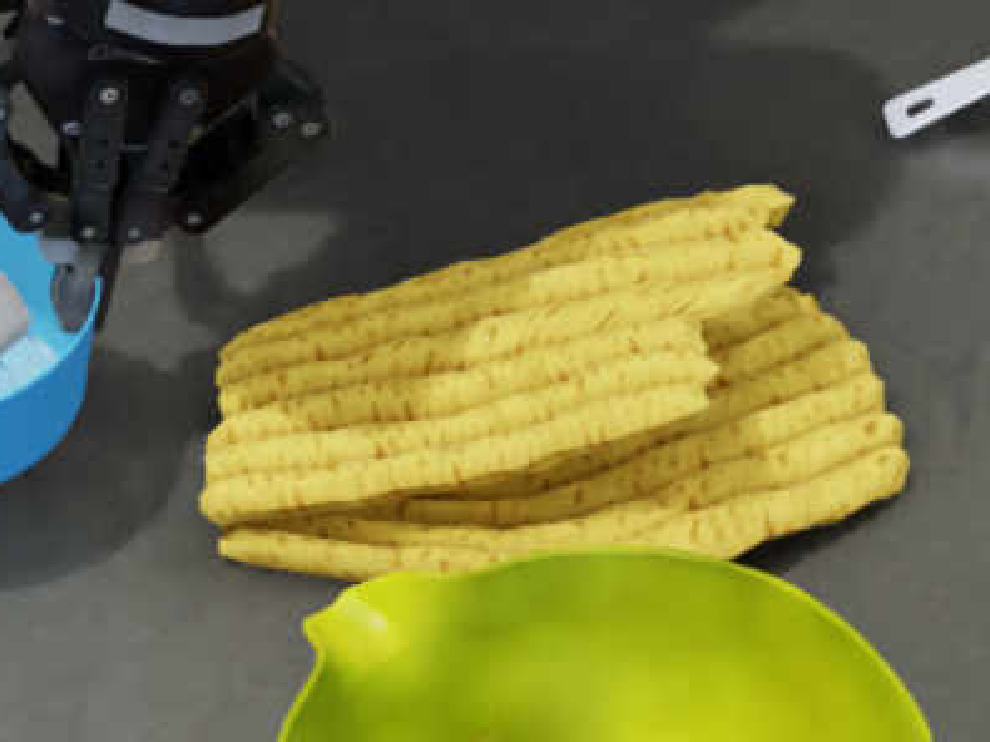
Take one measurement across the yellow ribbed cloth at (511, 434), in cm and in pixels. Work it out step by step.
Actual size ≈ 22.0 cm
Edges: (218, 523), (846, 333)
Size in pixels = √((846 - 218)² + (523 - 333)²) = 656 px
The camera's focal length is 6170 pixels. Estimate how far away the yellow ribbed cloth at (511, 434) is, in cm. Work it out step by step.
Distance from the camera = focal length × actual size / size in pixels = 6170 × 22.0 / 656 = 206.9 cm
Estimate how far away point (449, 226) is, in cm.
206.6
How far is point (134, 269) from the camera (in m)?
2.061
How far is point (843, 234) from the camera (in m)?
2.049
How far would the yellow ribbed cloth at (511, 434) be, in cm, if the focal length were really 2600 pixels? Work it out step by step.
Distance from the camera = focal length × actual size / size in pixels = 2600 × 22.0 / 656 = 87.2 cm
